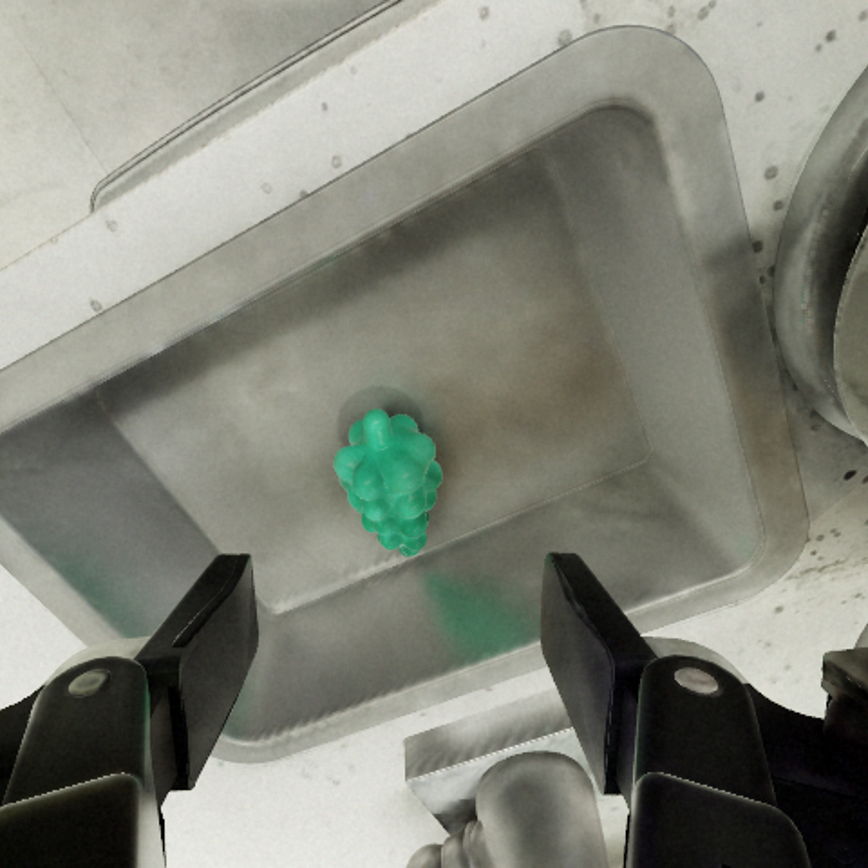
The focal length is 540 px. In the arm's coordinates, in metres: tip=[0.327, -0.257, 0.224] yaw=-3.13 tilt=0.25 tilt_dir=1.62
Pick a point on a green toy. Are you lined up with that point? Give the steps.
Green toy: at (395, 474)
Going straight down, the gripper lands at: (400, 376)
Gap right in the image ≈ -0.002 m
Gap up in the image ≈ -0.024 m
Image right, in the arm's axes = (cos(yaw), sin(yaw)) = (cos(-3.13), sin(-3.13)) = (-1.000, -0.012)
Image up, in the arm's axes = (-sin(yaw), cos(yaw)) = (0.012, -1.000)
Move = gap right × image right + gap up × image up = -0.002 × (-1.000, -0.012) + (-0.024) × (0.012, -1.000) = (0.002, 0.024) m
New position = tip + move = (0.327, -0.257) + (0.002, 0.024) = (0.329, -0.233) m
Length of the move = √(0.002² + 0.024²) = 0.024 m
Lined up (within 0.02 m)? 0.024 ≥ 0.02, so no
